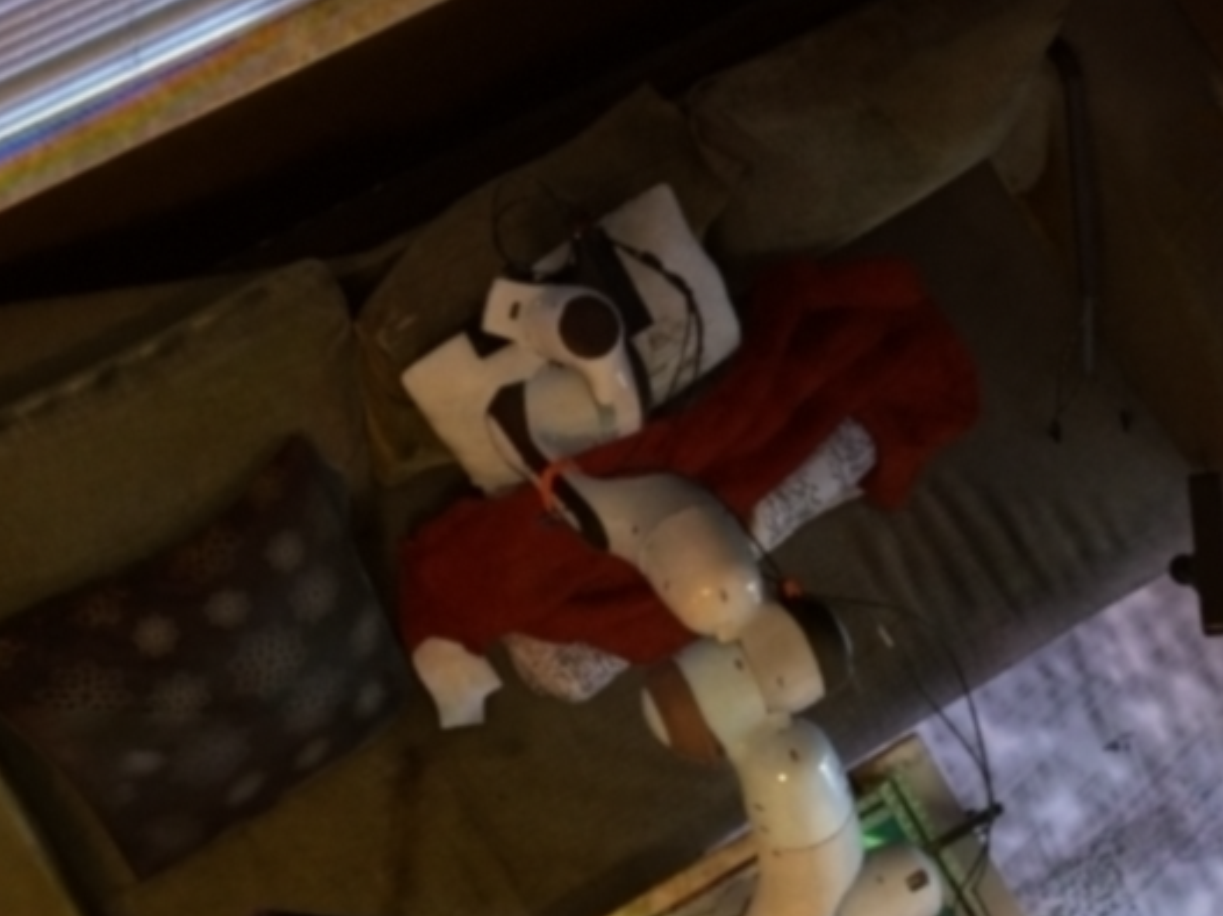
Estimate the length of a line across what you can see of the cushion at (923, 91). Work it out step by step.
Physical size ≈ 51.3 cm
Edges: (725, 184), (1057, 29)
Size in the image = sqrt((1057 - 725)^2 + (184 - 29)^2) = 366 px
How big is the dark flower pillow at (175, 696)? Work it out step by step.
Physical size ≈ 44.5 cm
Edges: (60, 775), (362, 569)
Size in the image = sqrt((362 - 60)^2 + (775 - 569)^2) = 366 px
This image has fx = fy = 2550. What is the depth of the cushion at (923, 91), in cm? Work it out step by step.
Distance from the camera = focal length * physical size / size in the image = 2550 * 51.3 / 366 = 357.4 cm
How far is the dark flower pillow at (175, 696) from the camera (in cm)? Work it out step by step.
Distance from the camera = focal length * physical size / size in the image = 2550 * 44.5 / 366 = 310.0 cm
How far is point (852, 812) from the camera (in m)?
2.62
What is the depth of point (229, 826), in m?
3.30
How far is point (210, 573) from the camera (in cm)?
310.1
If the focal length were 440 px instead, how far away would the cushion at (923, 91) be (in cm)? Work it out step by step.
Distance from the camera = focal length * physical size / size in the image = 440 * 51.3 / 366 = 61.7 cm
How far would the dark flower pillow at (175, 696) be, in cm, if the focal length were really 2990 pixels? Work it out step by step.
Distance from the camera = focal length * physical size / size in the image = 2990 * 44.5 / 366 = 363.5 cm
